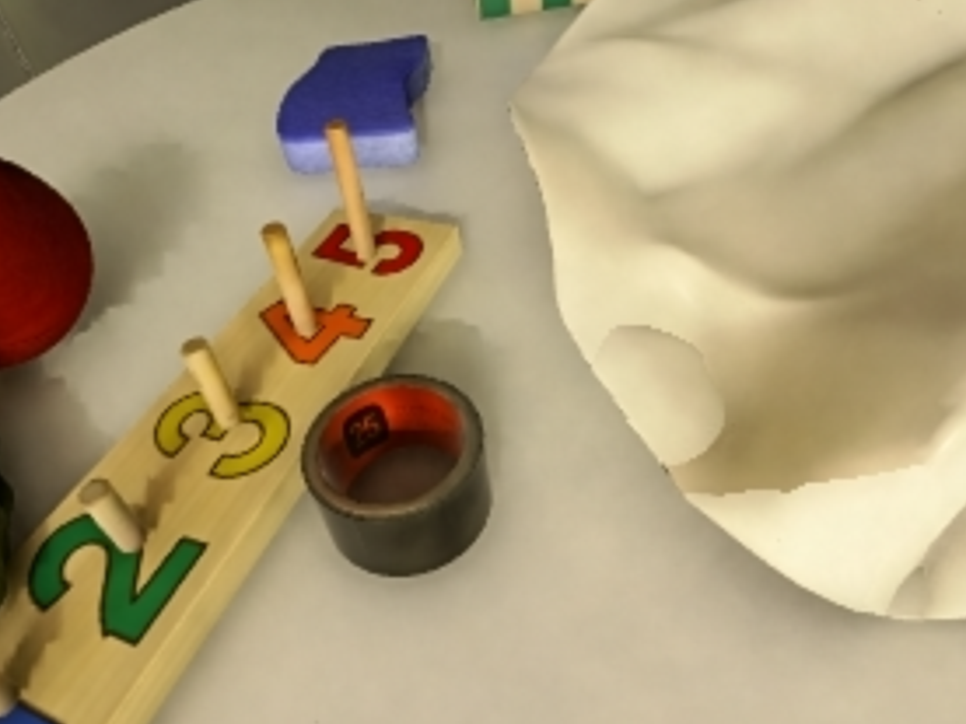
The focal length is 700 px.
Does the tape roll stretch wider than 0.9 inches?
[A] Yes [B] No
A

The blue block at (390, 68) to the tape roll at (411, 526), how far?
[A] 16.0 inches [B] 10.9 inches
B

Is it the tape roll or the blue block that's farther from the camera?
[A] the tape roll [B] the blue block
B

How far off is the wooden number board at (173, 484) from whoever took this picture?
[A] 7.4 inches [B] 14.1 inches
A

